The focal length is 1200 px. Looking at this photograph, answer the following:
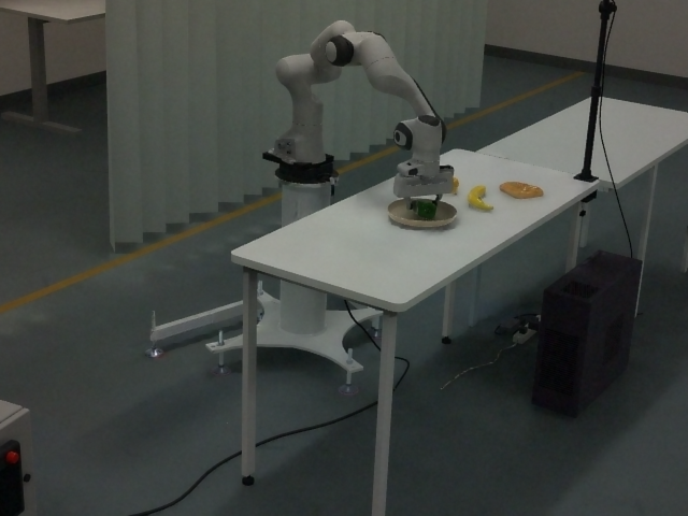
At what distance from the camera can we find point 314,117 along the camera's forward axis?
433.0 cm

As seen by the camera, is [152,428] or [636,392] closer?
[152,428]

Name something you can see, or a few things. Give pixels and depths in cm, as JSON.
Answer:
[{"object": "golden brown pastry", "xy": [509, 188], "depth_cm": 413.6}, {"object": "power strip", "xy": [532, 324], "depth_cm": 494.2}, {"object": "computer", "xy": [602, 311], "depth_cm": 426.4}, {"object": "green pepper", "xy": [426, 210], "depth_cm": 382.9}]

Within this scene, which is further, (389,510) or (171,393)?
(171,393)

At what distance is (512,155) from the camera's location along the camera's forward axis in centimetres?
474.3

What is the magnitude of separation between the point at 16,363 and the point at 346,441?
1.340 metres

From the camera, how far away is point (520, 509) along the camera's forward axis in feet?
12.421

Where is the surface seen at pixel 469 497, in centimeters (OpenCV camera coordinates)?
(39.9, 76.2, 383.6)

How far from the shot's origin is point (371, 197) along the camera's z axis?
4.068m

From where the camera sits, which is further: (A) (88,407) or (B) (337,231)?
(A) (88,407)

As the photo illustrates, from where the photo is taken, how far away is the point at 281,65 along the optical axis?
423.5 centimetres

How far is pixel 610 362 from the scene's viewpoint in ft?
14.711

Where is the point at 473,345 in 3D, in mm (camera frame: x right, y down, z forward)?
(522, 353, 4859)

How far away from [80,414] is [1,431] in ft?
3.163

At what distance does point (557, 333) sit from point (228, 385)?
1.218m

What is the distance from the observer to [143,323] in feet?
16.188

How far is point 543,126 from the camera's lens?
5158mm

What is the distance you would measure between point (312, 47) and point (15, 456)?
1.748 metres
